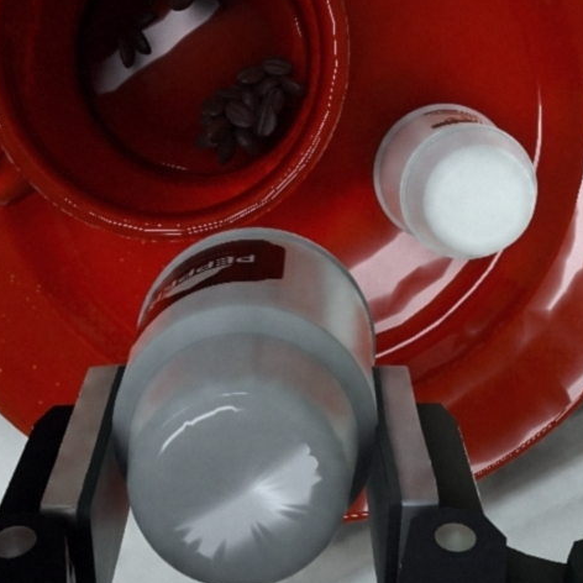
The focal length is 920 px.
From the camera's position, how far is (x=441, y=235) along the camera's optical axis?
24.0 cm

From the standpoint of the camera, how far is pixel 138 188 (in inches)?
10.39

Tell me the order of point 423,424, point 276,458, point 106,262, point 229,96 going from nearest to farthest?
point 276,458
point 423,424
point 229,96
point 106,262

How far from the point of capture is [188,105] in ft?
0.974

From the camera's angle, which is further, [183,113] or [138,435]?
[183,113]

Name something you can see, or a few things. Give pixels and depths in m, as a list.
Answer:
- coffee beans (225,131): 0.277 m
- small shaker bottle (423,134): 0.264 m
- grey pepper shaker (309,297): 0.142 m

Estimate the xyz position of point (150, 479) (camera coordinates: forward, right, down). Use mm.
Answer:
(114, -17, 23)

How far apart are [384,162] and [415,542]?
0.635 ft

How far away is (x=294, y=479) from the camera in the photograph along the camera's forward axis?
0.113m

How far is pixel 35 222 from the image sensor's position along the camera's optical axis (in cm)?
30.6

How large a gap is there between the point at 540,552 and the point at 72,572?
26.6 centimetres

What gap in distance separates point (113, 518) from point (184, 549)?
0.024 meters

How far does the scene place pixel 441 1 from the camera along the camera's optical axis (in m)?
0.292

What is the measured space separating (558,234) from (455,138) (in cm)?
7.4

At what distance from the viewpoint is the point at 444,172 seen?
0.772 feet

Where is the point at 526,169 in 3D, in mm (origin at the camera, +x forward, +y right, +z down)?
(237, 61, -31)

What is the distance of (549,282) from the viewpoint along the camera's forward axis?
30.2 centimetres

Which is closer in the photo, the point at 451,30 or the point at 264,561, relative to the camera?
the point at 264,561
